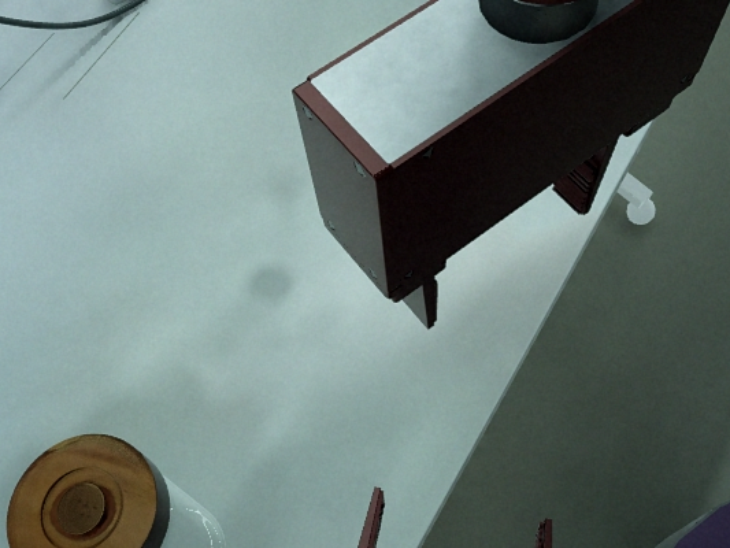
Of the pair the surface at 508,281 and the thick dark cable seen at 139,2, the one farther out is the thick dark cable seen at 139,2.
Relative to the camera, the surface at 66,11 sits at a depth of 32.8 inches.
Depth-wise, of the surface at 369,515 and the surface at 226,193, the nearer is the surface at 369,515.
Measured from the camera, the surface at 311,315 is 25.8 inches away.
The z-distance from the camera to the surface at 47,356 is 25.8 inches.
